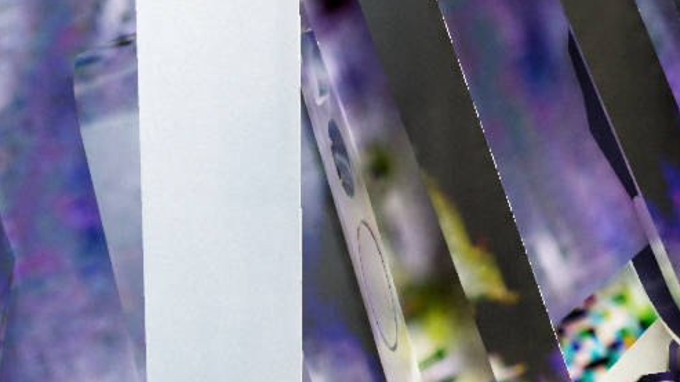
For point (x=275, y=219) versus point (x=4, y=95), closer to the camera is point (x=275, y=219).
Of point (x=180, y=248) and point (x=62, y=33), the one with the larger depth is point (x=62, y=33).
In camera coordinates, point (x=253, y=293) has a depth of 9.5 centimetres.
The image puts point (x=286, y=79) at a depth of 9.2 centimetres.
Measured from the camera, point (x=149, y=208) is 9.3 centimetres away.
